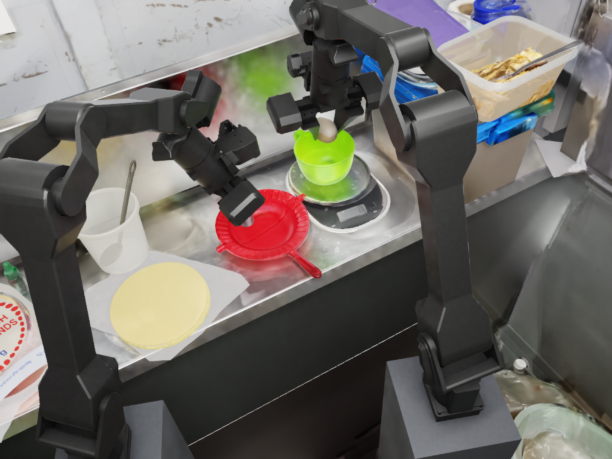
Prompt: In terms of distance to the camera, which is greater: the yellow dough round seen at (159,305) or the red dough press?
Response: red dough press

Prompt: What's the actual width of the yellow dough round seen at (159,305) in centimeters? Round it.
Response: 15

